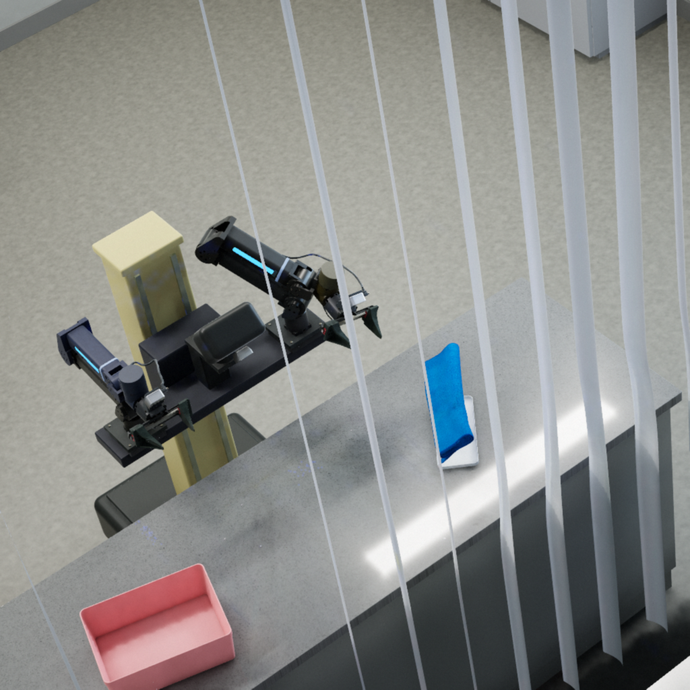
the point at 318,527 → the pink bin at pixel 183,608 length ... 0.39 metres.
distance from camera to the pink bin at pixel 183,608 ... 4.31 metres.
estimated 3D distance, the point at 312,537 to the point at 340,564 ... 0.12 metres.
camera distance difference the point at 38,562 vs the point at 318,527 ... 1.13 metres.
